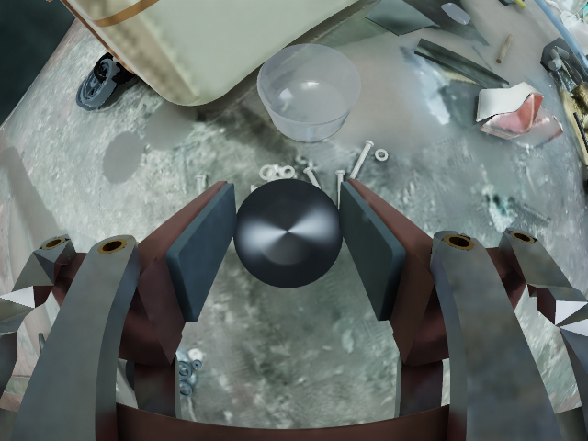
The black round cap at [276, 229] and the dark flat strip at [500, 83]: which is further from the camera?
the dark flat strip

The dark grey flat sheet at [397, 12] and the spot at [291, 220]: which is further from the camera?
the dark grey flat sheet at [397, 12]

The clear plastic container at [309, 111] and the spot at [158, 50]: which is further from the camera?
the clear plastic container at [309, 111]

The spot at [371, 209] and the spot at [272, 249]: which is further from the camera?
the spot at [272, 249]

